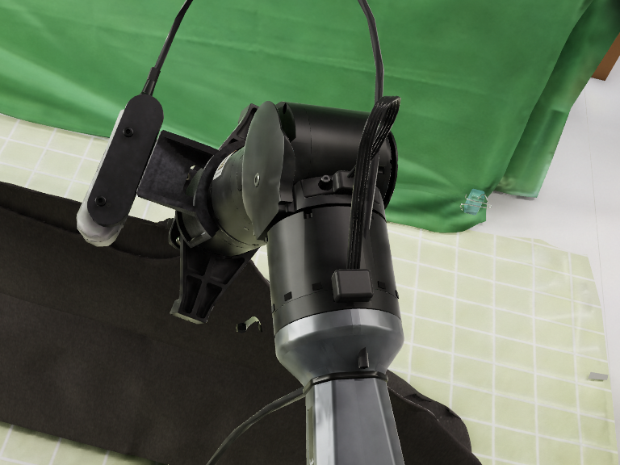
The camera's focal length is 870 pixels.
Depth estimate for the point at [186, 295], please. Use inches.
21.2 inches
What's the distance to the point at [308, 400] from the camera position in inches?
14.7 inches
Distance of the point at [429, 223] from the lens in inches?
42.9 inches
